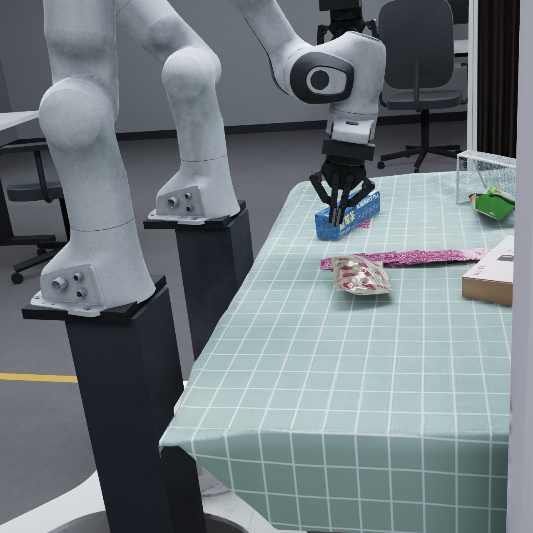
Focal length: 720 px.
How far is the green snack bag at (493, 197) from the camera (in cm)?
154.3
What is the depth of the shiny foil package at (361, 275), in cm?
125.3
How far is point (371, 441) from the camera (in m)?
0.846
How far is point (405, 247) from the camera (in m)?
1.412
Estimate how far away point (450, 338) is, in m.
1.041
